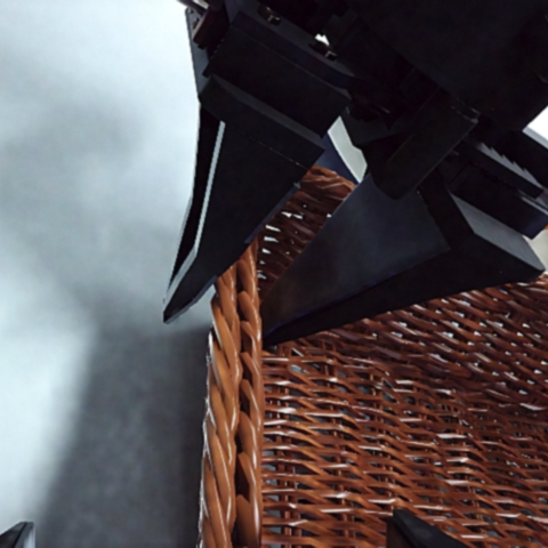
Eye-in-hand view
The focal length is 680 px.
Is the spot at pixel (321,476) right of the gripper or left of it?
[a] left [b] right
b
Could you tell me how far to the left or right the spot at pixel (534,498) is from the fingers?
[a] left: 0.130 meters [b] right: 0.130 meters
b
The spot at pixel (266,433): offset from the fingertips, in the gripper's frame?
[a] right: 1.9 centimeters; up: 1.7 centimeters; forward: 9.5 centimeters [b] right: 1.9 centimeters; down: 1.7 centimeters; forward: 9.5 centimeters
b
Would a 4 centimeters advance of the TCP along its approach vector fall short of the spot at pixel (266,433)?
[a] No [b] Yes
b
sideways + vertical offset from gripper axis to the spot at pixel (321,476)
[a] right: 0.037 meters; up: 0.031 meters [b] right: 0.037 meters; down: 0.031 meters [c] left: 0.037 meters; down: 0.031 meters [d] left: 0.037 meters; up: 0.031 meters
b
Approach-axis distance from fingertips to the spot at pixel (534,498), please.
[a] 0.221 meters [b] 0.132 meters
b
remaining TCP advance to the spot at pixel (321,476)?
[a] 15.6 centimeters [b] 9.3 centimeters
b
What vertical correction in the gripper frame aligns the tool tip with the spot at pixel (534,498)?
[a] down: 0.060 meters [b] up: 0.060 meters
a
